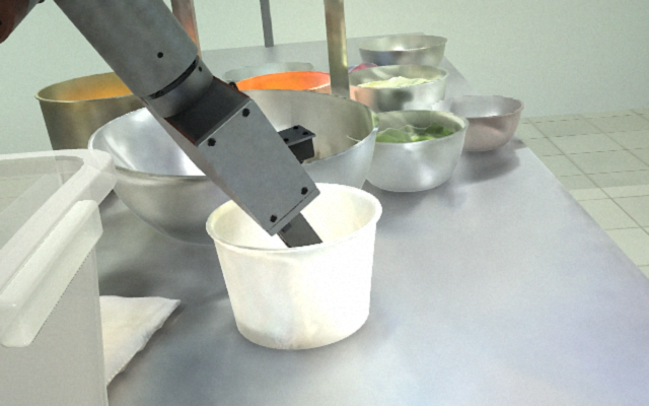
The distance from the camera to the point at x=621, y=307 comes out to 57.1 cm.
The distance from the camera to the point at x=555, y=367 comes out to 50.3 cm.
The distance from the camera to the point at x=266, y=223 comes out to 44.9 cm.
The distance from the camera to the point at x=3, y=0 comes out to 32.6 cm.
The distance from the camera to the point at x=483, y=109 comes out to 104.9 cm.
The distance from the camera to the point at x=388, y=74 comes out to 114.1 cm.
